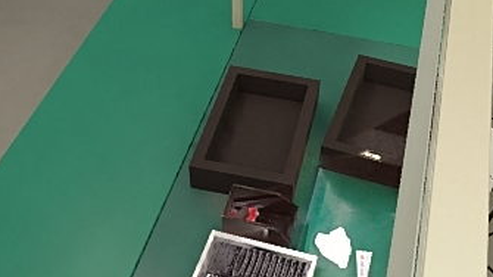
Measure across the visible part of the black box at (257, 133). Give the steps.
True span ≈ 37.6 cm
Edges: (207, 121), (305, 146)
Apparent span = √((305 − 207)² + (146 − 121)²) = 101 px
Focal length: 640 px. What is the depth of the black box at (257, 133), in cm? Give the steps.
Distance = focal length × true span ÷ apparent span = 640 × 37.6 ÷ 101 = 238.3 cm
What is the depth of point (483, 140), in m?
0.823
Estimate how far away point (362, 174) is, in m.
2.363
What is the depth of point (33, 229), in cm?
217.4
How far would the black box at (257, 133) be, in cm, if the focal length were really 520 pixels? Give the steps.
Distance = focal length × true span ÷ apparent span = 520 × 37.6 ÷ 101 = 193.6 cm
